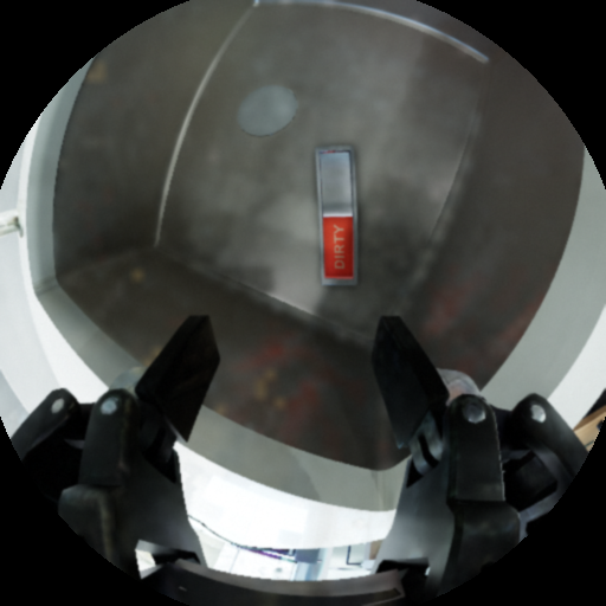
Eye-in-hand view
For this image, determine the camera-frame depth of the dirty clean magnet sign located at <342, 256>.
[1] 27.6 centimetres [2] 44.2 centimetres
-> [1]
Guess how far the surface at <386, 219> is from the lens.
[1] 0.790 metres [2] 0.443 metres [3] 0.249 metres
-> [3]
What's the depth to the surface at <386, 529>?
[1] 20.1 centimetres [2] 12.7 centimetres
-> [2]
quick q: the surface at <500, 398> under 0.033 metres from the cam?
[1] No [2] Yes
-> [1]
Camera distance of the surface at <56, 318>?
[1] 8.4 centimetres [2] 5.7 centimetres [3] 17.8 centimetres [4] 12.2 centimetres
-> [4]
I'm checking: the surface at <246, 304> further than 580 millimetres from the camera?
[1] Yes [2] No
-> [2]
